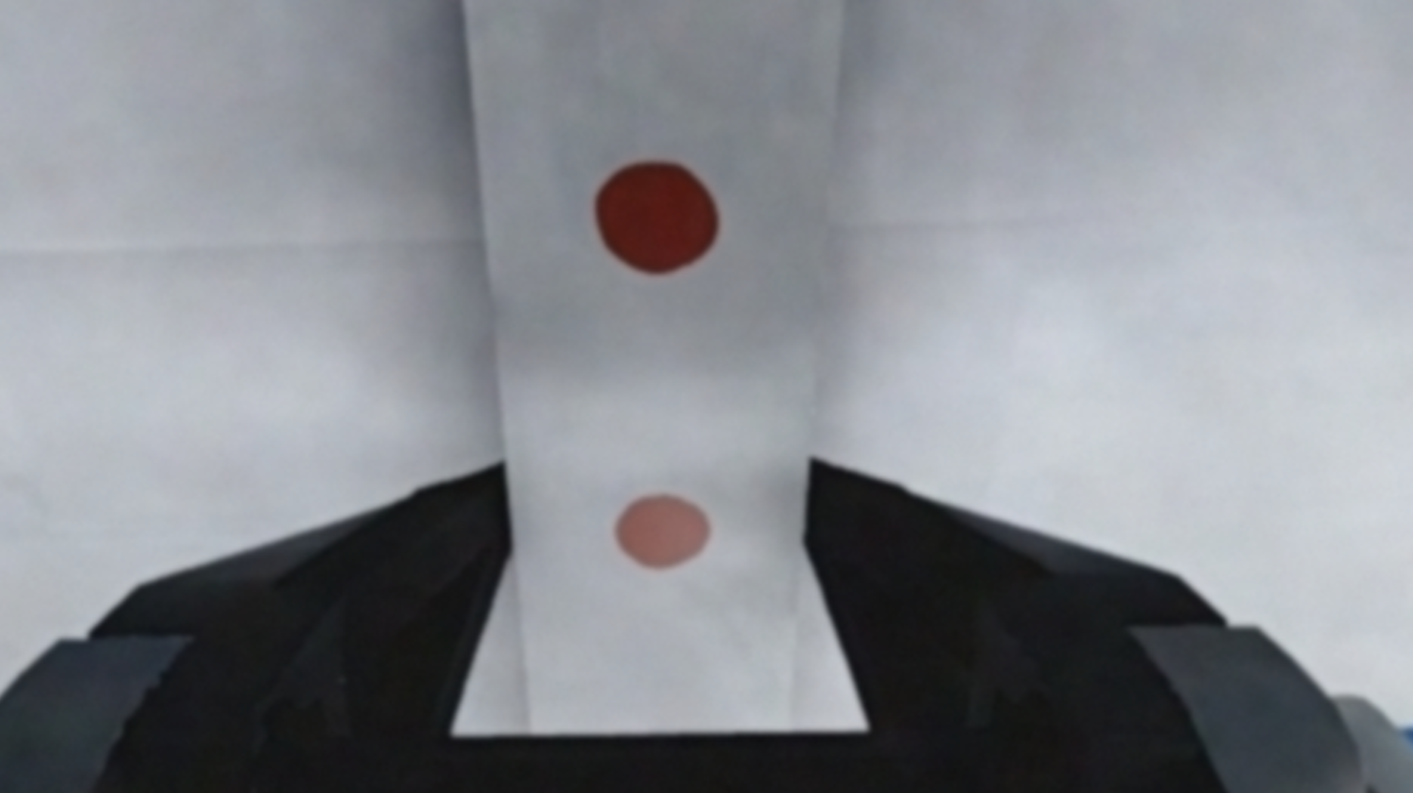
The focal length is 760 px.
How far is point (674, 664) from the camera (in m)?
0.153
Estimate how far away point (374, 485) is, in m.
0.176
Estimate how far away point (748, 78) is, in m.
0.112
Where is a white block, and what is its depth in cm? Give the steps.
Position in the image: (655, 445)
Opposite edges: (490, 300), (820, 300)
Size in the image = 820 − 490 = 330 px
Actual size ≈ 5.4 cm
Depth = focal length × actual size / size in the image = 760 × 5.4 / 330 = 12.4 cm
